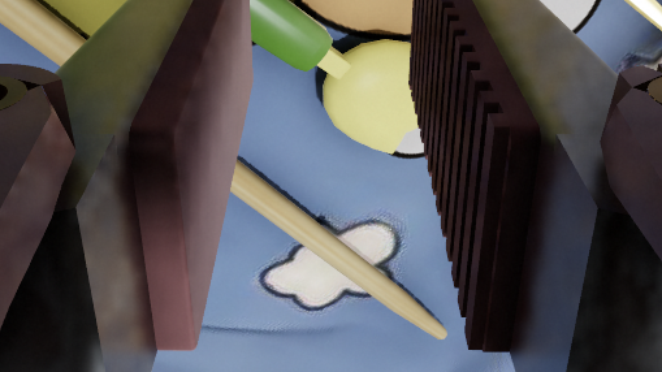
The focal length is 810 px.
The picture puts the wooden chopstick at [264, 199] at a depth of 16.9 cm.
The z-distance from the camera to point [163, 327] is 6.1 cm.
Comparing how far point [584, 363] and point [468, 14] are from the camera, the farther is point [468, 14].
